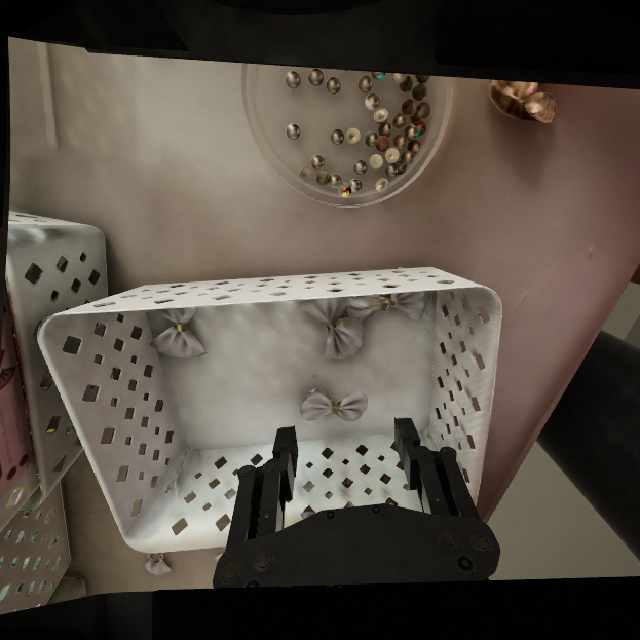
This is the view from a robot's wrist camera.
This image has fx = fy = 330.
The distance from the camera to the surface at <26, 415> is 15.1cm.
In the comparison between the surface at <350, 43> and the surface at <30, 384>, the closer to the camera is the surface at <350, 43>.
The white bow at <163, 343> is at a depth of 19.8cm.
